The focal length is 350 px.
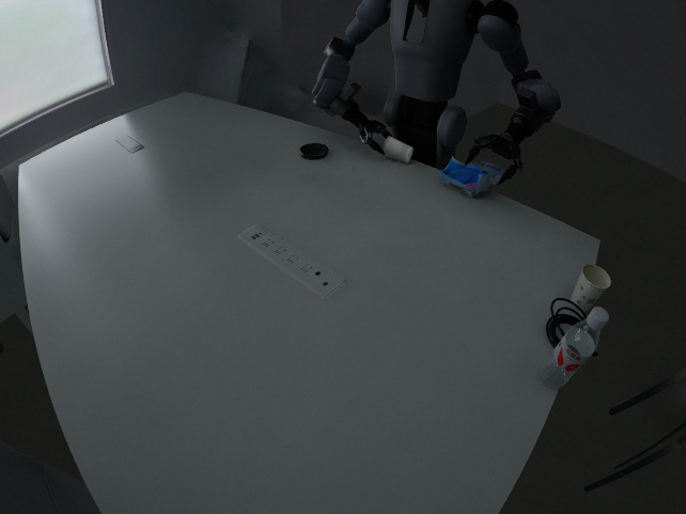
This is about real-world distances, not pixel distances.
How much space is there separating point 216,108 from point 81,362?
57.15 inches

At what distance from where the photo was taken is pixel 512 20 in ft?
2.35

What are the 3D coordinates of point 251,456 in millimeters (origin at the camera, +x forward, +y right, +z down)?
(439, -134, 291)

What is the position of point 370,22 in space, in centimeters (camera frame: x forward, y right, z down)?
(98.9, 8.6, -78.9)

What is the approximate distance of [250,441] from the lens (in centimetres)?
45.6

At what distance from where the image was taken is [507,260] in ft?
2.45

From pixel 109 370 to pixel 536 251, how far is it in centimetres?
97.1

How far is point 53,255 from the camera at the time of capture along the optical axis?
0.75 m

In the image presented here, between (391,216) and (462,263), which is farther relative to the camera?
(391,216)

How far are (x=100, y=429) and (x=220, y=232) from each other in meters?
0.53

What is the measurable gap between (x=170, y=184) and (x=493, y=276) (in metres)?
0.98

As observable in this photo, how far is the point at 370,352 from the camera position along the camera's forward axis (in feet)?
1.90

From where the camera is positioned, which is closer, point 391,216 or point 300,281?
point 300,281

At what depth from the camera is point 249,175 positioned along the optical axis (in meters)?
1.04

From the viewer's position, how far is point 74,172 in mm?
1139

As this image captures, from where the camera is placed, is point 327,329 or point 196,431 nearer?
point 196,431

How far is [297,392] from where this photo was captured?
0.52 metres
